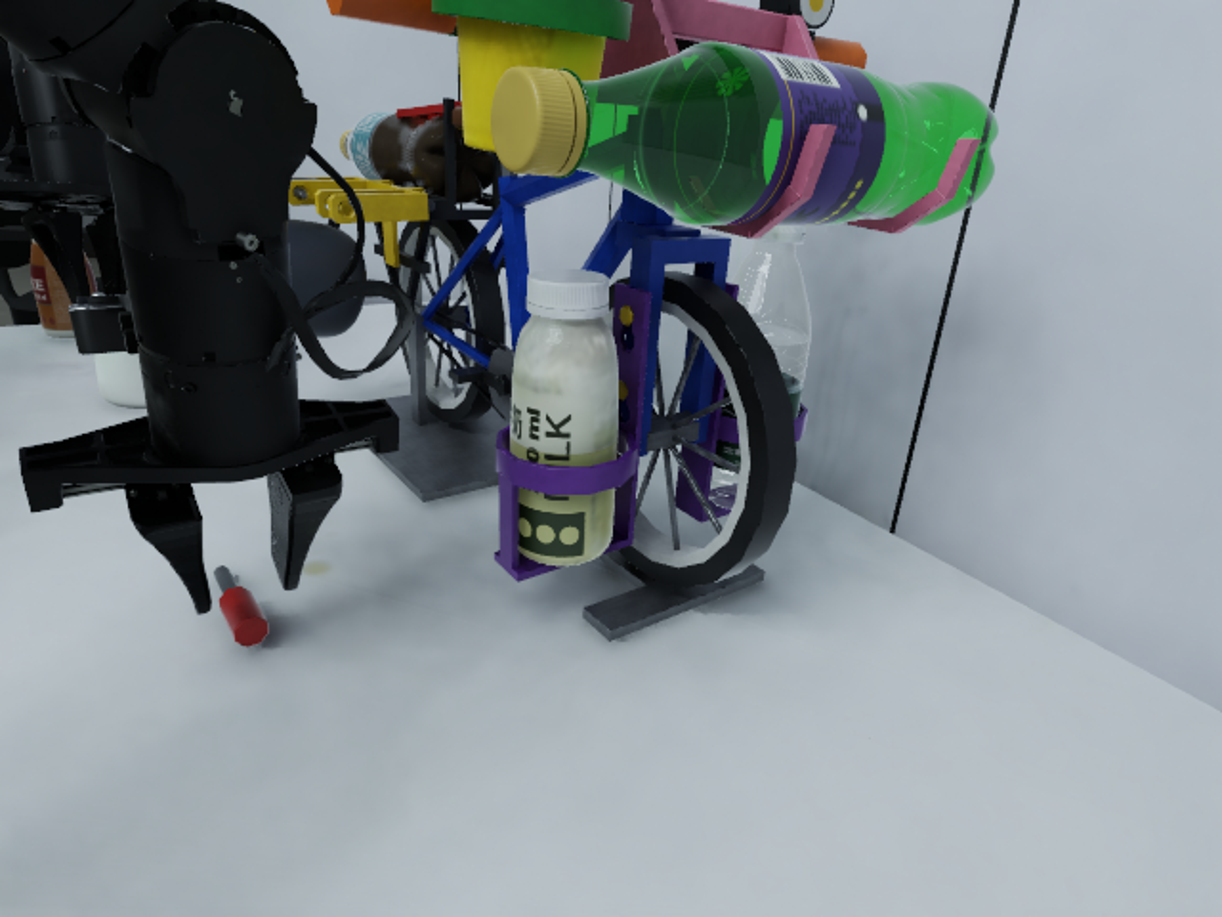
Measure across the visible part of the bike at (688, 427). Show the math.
Physical span ≈ 21.3 cm
Edge pixels: (687, 227), (689, 609)
Apparent span = √((689 − 687)² + (609 − 227)²) = 382 px
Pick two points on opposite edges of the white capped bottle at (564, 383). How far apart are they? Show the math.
Physical span ≈ 9.3 cm
Edge pixels: (564, 269), (564, 465)
Apparent span = 465 − 269 = 196 px
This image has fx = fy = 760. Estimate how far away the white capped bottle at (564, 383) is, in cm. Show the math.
Depth = focal length × physical span ÷ apparent span = 760 × 9.3 ÷ 196 = 36.1 cm
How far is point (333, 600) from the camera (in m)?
0.43
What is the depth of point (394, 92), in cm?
101.8
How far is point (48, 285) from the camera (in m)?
0.82
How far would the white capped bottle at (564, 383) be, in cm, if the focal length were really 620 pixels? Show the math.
Depth = focal length × physical span ÷ apparent span = 620 × 9.3 ÷ 196 = 29.4 cm
